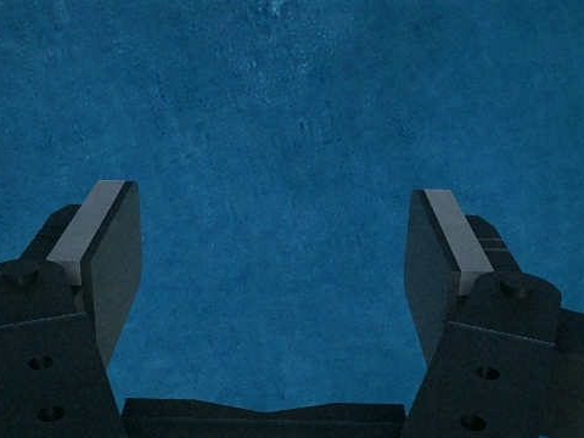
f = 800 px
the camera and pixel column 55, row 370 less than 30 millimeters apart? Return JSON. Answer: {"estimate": false}
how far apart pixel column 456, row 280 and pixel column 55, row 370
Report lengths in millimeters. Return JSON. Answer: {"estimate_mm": 62}
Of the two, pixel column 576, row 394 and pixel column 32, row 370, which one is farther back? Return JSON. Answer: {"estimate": "pixel column 576, row 394"}
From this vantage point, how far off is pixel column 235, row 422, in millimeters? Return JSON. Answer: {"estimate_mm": 85}
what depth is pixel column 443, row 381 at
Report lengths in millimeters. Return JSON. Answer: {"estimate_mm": 82}
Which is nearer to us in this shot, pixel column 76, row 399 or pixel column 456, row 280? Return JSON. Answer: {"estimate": "pixel column 76, row 399"}
